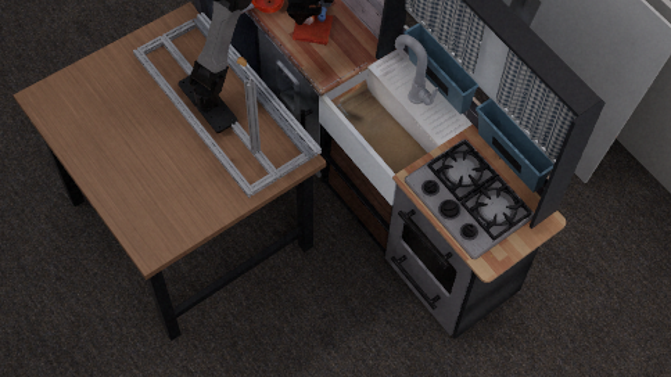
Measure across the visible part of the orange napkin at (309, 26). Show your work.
True size ≈ 10.0 cm
Opposite edges: (295, 24), (329, 30)
Size in pixels = sqrt((329 - 295)^2 + (30 - 24)^2) = 35 px
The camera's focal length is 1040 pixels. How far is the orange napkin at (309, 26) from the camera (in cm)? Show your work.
Distance from the camera = focal length * true size / size in pixels = 1040 * 10.0 / 35 = 297.1 cm
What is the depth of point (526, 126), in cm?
263.5
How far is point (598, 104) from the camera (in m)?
2.325
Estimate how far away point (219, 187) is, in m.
2.738
